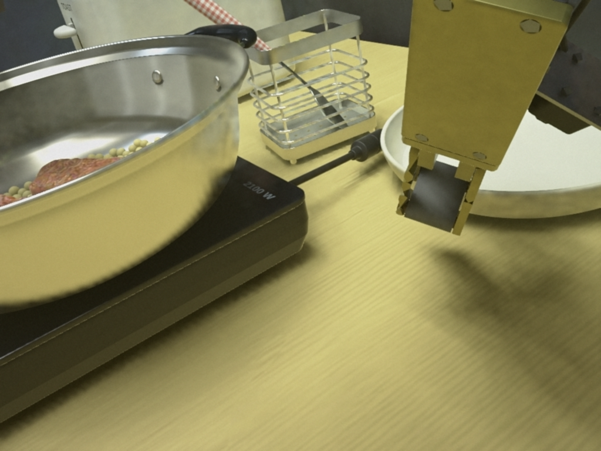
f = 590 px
**The silver wire utensil basket at pixel (285,127) is how far from the camera?**
0.505 m

**The black power cord at pixel (362,148) is how far from the camera?**
0.462 m

**The point at (483,236) is how far from the camera?**
0.379 m

**The point at (587,249) is how far from the camera?**
0.347 m

**The point at (14,16) is how far from the camera?**
0.982 m

**The point at (176,0) is how far from the camera?**
0.603 m

**Estimate how far from the lens the point at (442,301) is.**
0.336 m

**Camera-to-point at (490,371) range?**
0.287 m

